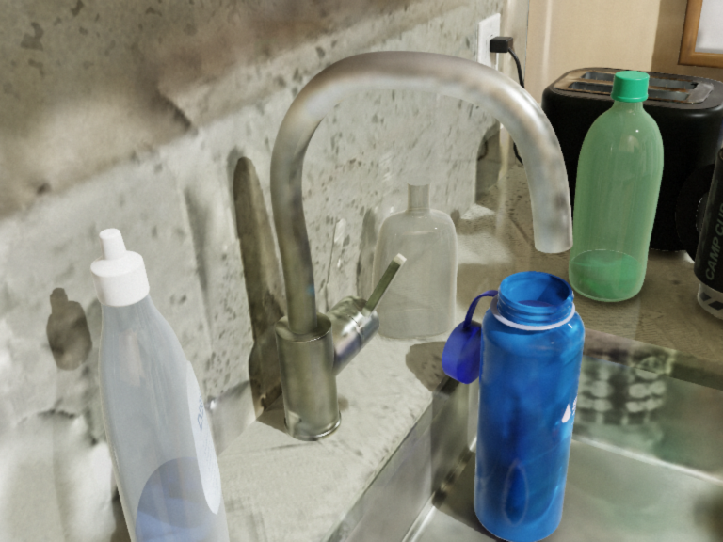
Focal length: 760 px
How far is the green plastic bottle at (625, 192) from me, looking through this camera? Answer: 79.5 centimetres
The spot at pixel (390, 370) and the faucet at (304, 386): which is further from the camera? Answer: the spot at pixel (390, 370)
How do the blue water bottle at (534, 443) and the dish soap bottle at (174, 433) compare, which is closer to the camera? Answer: the dish soap bottle
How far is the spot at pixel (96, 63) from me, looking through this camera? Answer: 47.4 centimetres
